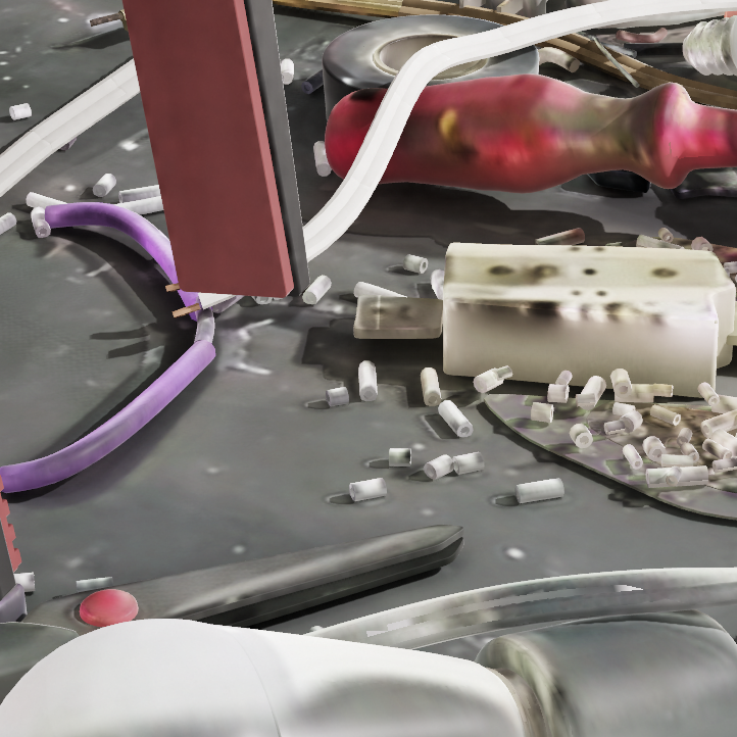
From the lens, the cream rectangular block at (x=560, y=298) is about 605 mm away.
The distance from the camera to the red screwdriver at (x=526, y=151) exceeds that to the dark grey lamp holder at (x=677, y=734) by 230 mm.
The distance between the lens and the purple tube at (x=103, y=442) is 571 mm.
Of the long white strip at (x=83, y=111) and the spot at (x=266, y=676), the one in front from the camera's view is the spot at (x=266, y=676).
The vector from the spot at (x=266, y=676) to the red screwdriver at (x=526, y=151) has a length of 290 mm.
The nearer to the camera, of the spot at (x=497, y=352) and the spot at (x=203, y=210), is the spot at (x=203, y=210).
